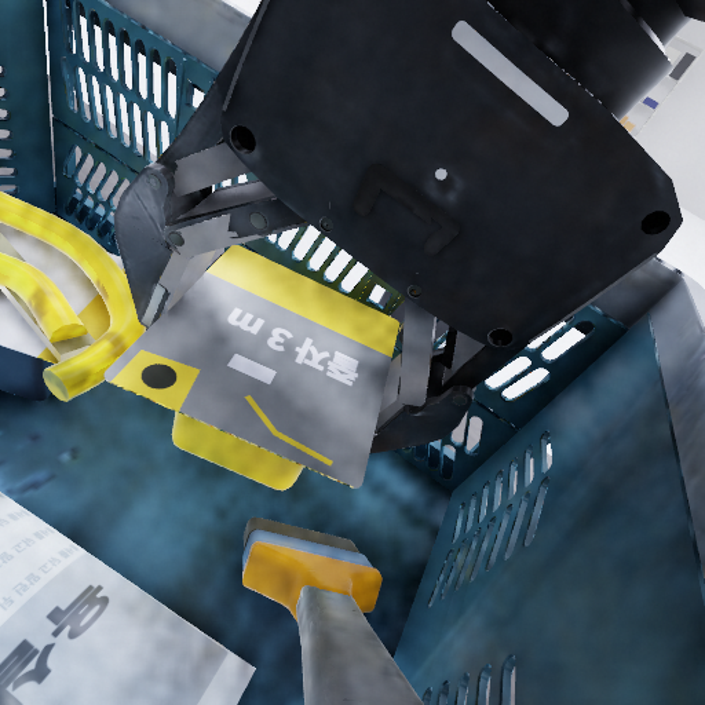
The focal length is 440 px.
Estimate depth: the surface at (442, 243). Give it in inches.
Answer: 3.5
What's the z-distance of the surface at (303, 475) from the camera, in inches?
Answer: 8.1
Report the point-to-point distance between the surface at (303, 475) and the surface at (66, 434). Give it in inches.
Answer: 3.9
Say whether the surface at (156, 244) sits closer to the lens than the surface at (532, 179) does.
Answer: No.
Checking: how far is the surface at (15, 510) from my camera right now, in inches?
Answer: 5.2
